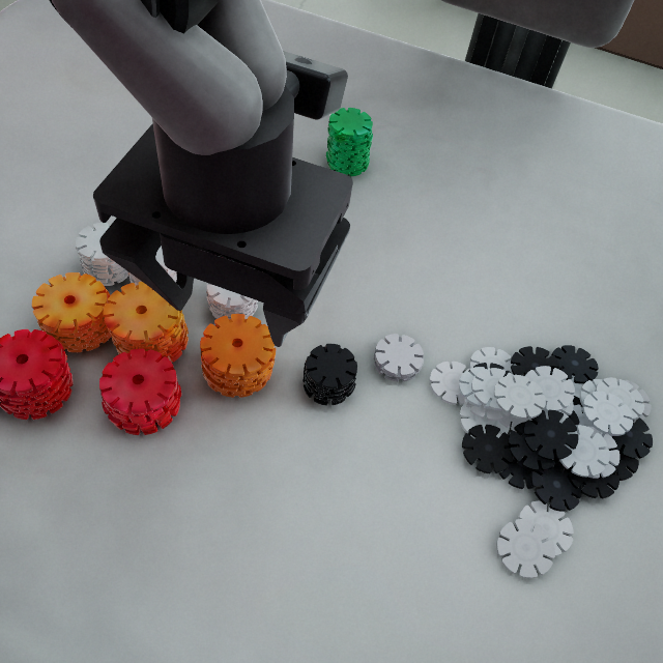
| distance camera to the surface at (419, 247) (metres) | 0.50 |
| farther from camera (the surface at (444, 19) vs the surface at (94, 439)) | surface at (444, 19) |
| estimated depth of the surface at (597, 550) (metres) | 0.38 |
| the surface at (86, 219) depth estimate (metres) | 0.49 |
| the surface at (463, 566) camera distance (metres) | 0.37 |
| measured depth of the surface at (637, 495) (metres) | 0.40 |
| real distance the surface at (86, 219) to the surface at (463, 566) (metres) | 0.35 |
